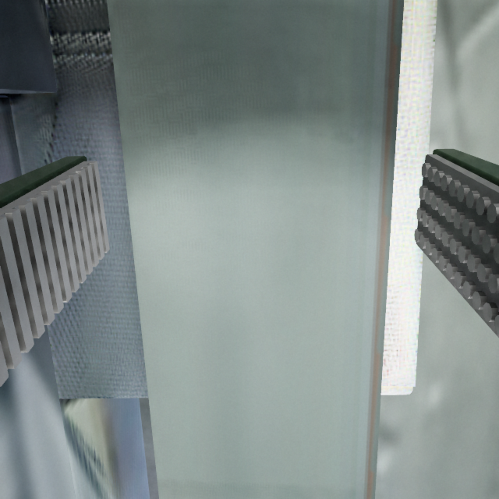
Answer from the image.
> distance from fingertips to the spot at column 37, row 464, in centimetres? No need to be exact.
12cm
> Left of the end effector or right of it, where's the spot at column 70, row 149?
left
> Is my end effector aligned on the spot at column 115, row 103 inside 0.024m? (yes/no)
no
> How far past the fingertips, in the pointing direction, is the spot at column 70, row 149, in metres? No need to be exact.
0.04m
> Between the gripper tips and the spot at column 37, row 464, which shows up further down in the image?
the spot at column 37, row 464
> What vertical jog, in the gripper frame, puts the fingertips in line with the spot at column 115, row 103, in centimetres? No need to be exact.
up by 2cm
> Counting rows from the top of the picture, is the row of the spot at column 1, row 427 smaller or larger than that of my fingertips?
larger
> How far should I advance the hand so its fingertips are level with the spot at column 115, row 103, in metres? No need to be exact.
0.04m
